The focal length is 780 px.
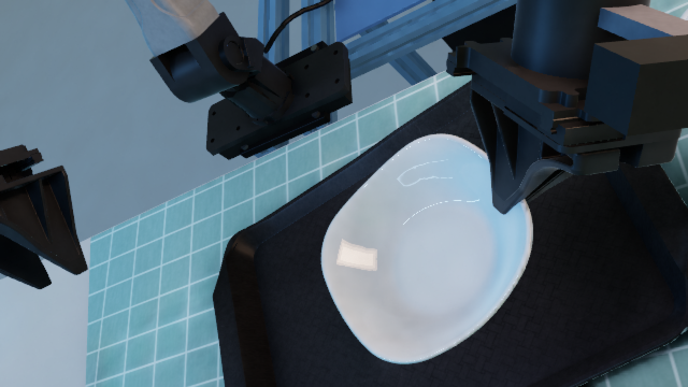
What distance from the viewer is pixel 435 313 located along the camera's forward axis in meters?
0.456

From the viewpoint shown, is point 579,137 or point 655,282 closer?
point 579,137

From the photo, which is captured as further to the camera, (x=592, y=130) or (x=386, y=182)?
(x=386, y=182)

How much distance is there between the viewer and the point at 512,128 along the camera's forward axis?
0.398 meters

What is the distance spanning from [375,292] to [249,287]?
0.344m

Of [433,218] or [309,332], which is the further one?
[309,332]

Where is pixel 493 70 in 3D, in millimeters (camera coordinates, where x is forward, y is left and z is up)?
(358, -69, 56)

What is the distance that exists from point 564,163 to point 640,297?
28.2 centimetres

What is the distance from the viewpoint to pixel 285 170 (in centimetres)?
86.1

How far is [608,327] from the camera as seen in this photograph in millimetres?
577

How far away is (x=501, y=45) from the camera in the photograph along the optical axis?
0.380 meters

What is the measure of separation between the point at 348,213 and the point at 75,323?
1.988 feet

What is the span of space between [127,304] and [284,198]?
0.245 m

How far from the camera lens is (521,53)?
0.350 meters

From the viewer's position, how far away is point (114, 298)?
3.105ft

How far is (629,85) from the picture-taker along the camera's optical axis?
0.847 feet

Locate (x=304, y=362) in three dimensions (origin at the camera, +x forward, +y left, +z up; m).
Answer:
(0.730, 0.037, -0.158)
